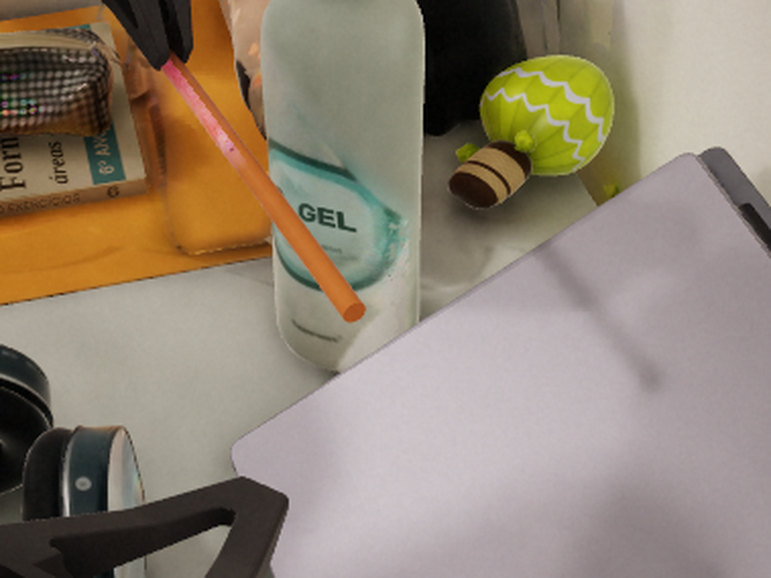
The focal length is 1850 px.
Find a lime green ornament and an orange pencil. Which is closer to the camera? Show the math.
Lime green ornament: pixel (572, 102), depth ≈ 89.2 cm
Orange pencil: pixel (269, 196), depth ≈ 56.4 cm
Depths: 56.4 < 89.2
Answer: orange pencil
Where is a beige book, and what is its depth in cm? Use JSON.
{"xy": [9, 176], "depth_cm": 92.6}
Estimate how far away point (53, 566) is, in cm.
40.0
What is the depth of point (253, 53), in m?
0.909
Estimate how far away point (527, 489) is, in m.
0.688
